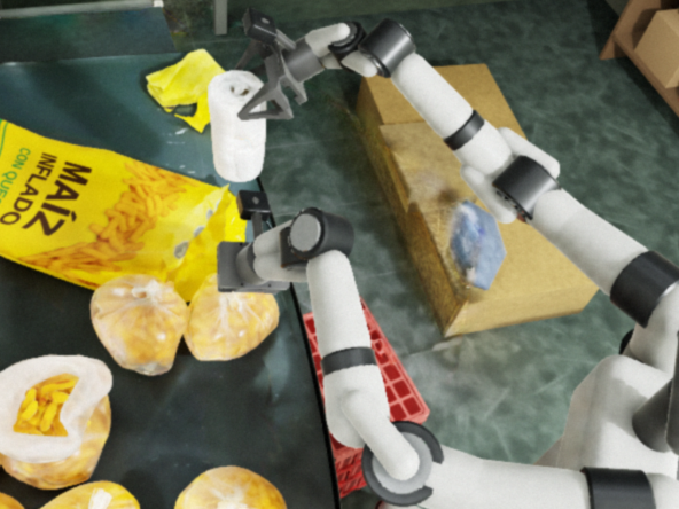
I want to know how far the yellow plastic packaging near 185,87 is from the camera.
5.0 feet

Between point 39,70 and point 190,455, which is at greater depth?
Point 39,70

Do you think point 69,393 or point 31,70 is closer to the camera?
Point 69,393

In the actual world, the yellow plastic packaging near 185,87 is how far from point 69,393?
2.5 feet

